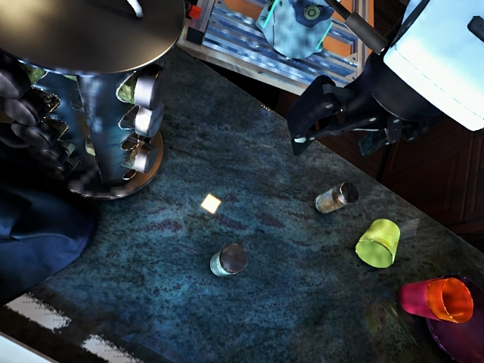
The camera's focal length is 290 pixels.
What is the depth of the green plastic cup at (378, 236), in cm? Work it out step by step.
Real span: about 10.6 cm
Opposite edges: (371, 266), (383, 218)
Span in the image = sqrt((383 - 371)^2 + (266 - 218)^2) = 49 px
Depth = focal length * real span / span in the image = 290 * 10.6 / 49 = 62.7 cm
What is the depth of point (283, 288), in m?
0.565
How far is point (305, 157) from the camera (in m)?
0.692
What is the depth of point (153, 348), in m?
0.465
